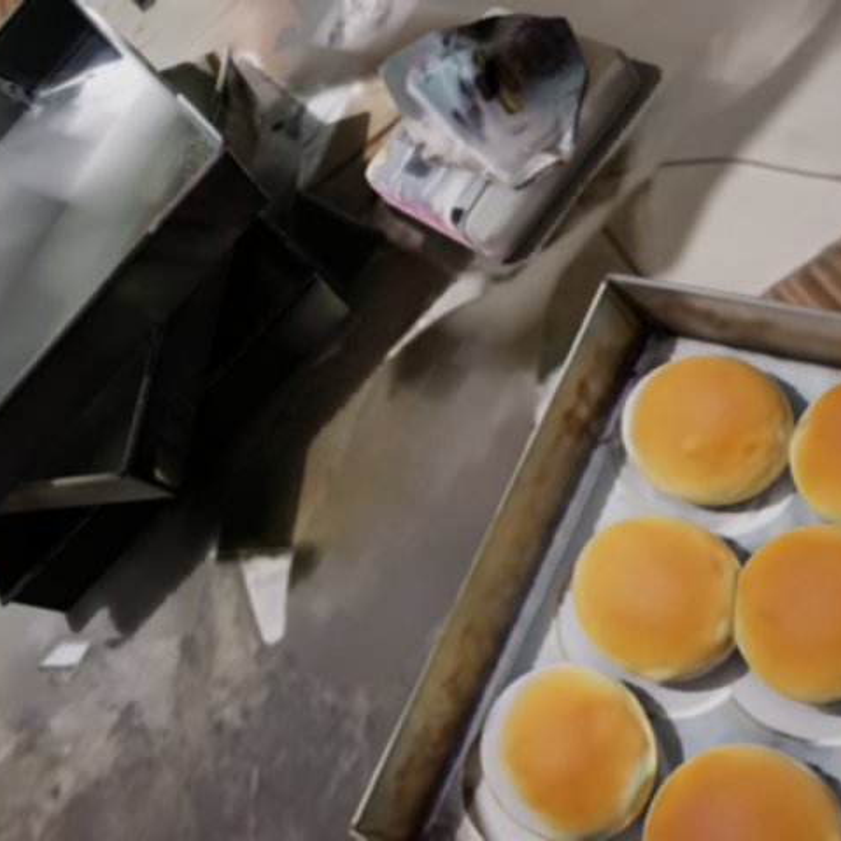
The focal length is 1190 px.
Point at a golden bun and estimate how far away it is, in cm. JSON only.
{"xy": [586, 742], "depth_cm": 71.0}
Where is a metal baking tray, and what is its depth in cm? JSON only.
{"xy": [53, 289], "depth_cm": 103.0}
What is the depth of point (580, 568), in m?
0.771
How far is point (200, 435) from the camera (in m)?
1.028
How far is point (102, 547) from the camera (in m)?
1.049
